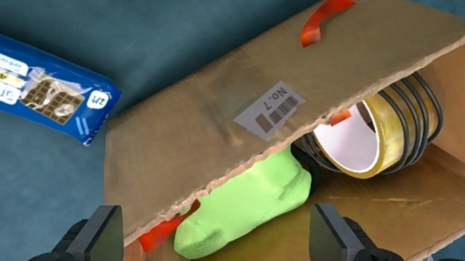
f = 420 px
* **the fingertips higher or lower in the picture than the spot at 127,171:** lower
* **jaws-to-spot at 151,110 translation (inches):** 1.9 to the left, 0.7 up and 6.9 forward
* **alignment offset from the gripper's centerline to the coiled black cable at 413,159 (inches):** 5.5 to the right and 0.6 down
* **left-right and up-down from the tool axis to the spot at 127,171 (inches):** 2.2 to the left and 0.4 down
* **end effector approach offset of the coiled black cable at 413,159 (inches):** 5.5
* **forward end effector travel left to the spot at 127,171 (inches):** 4.3
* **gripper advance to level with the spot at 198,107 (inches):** 5.6
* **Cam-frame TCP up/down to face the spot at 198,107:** up
